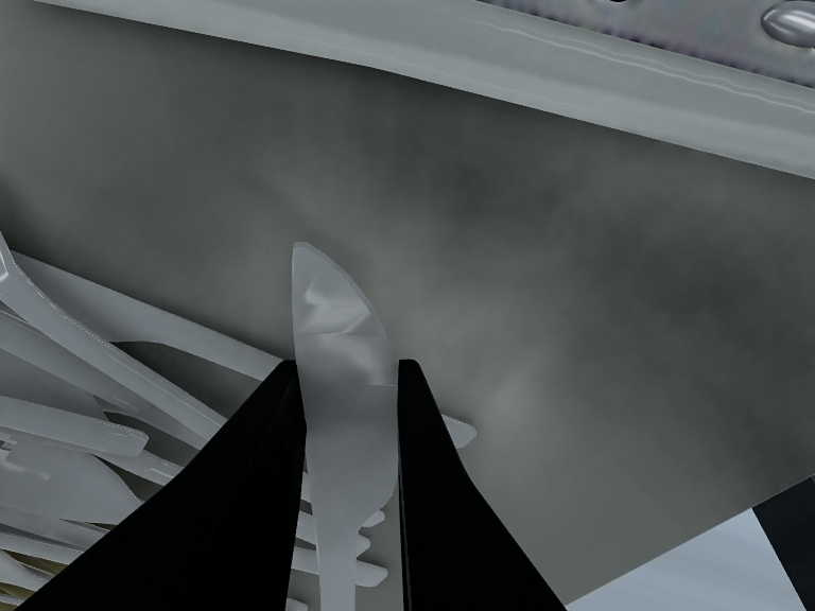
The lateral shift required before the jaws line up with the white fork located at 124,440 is 60 mm to the left.
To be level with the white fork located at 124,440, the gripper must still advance 14 mm.
